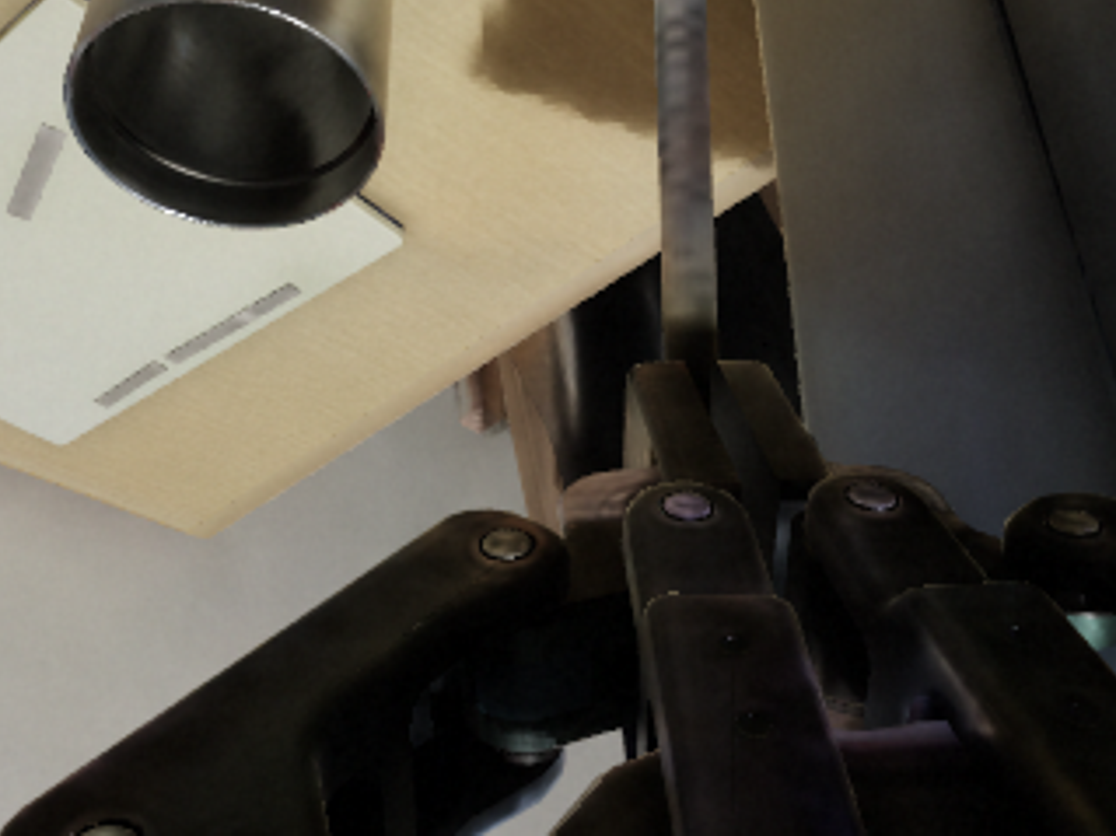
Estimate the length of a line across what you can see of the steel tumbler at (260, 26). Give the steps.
Actual span ≈ 7.6 cm
Edge pixels: (83, 16), (391, 34)
Apparent span = √((391 - 83)² + (34 - 16)²) = 309 px
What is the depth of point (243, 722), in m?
0.10
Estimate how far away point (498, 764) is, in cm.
12.4
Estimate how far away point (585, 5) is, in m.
0.52
